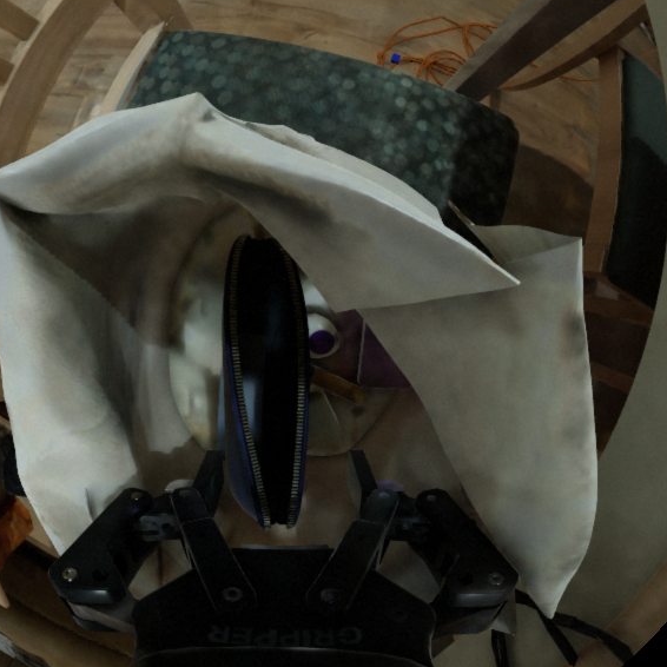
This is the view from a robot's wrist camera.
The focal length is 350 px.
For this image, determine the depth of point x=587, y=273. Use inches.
Maybe 16.5 in.
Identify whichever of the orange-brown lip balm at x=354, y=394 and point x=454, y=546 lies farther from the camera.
It's the orange-brown lip balm at x=354, y=394.
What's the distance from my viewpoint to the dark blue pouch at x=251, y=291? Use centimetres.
Roughly 27.9 cm from the viewpoint.
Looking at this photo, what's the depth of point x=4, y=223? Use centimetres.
Depth: 6.1 cm.
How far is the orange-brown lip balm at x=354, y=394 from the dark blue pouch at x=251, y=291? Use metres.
roughly 0.127 m
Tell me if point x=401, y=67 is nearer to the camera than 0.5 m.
No.
